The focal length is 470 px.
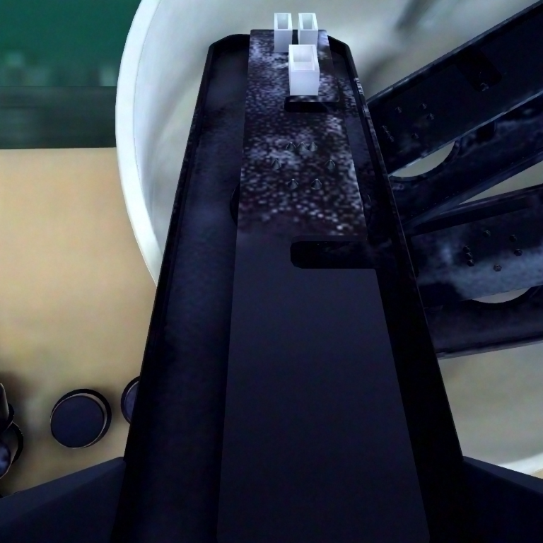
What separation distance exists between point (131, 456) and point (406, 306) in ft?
0.185

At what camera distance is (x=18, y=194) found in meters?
0.181

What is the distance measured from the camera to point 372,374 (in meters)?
0.070

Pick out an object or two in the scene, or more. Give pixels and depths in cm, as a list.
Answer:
- black cap (79, 412): 16.1 cm
- long dark circuit board (324, 352): 7.3 cm

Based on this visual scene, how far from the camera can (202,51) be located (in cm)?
16.9

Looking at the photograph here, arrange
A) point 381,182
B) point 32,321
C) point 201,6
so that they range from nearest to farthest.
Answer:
point 381,182, point 201,6, point 32,321

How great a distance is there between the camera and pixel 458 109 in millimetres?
149

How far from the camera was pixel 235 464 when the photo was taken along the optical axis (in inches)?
2.41

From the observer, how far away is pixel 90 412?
0.532ft

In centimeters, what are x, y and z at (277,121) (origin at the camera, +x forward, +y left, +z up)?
(11.8, -0.2, 3.7)

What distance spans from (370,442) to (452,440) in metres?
0.016

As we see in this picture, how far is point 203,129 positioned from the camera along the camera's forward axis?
0.136m

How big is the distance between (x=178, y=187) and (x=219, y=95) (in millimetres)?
52

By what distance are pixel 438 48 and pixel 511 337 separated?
0.129 m

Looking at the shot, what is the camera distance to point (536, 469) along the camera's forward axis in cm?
12.0

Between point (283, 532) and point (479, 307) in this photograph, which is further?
point (479, 307)

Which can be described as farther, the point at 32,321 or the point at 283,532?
the point at 32,321

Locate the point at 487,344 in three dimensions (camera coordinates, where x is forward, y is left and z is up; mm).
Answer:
(147, -67, -23)
